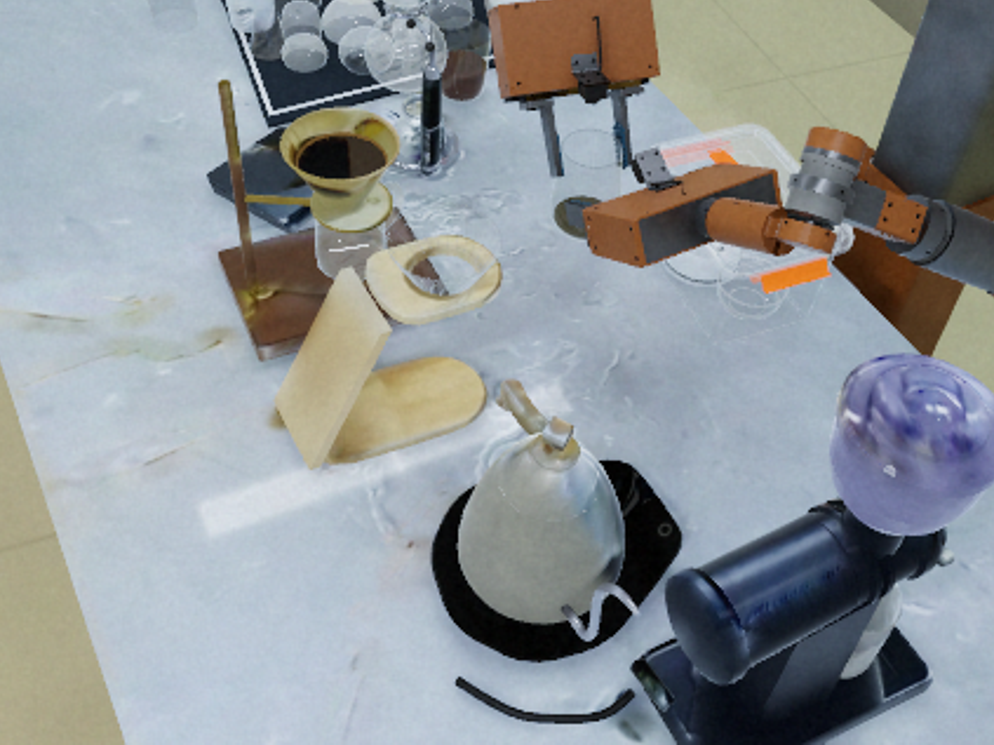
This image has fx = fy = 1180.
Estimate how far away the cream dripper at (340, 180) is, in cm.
119.0
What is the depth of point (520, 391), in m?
1.02
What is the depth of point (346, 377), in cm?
108.5
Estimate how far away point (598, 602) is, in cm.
90.7
